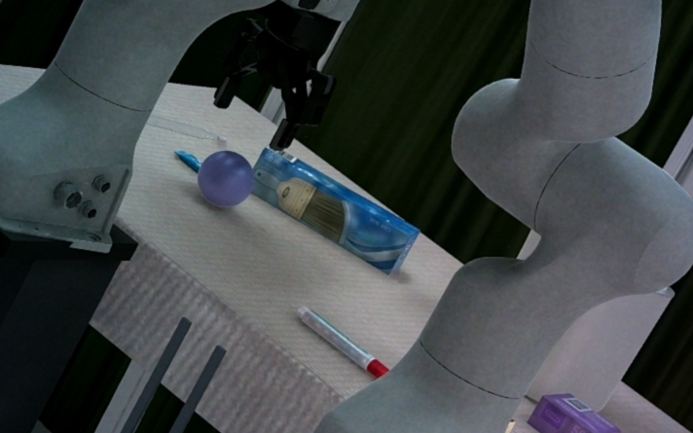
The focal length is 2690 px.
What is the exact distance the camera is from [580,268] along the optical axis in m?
2.337

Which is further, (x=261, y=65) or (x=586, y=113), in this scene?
(x=261, y=65)

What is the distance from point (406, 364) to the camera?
2.426m

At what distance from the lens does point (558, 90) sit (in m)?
2.235

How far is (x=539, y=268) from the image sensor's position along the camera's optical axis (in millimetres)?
2349

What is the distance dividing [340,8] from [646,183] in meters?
0.686

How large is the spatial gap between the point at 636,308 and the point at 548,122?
2.369 ft

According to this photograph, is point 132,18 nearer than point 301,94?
Yes

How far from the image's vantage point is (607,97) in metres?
2.230

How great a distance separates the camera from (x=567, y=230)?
7.667 ft

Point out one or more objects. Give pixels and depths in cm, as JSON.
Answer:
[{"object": "purple ball", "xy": [234, 182], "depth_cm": 299.1}, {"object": "purple pack", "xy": [555, 423], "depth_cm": 286.3}, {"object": "long blue package", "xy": [282, 172], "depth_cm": 312.0}]

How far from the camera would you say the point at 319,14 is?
2.921 metres

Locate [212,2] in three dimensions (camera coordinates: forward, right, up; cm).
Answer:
(257.5, -12.8, 20.5)

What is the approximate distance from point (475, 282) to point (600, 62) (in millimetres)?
279

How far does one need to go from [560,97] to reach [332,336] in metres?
0.624

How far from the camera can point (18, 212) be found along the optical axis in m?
2.594

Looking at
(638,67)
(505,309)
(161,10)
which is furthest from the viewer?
(161,10)

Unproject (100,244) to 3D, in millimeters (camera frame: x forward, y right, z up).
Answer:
(2657, -243, -28)
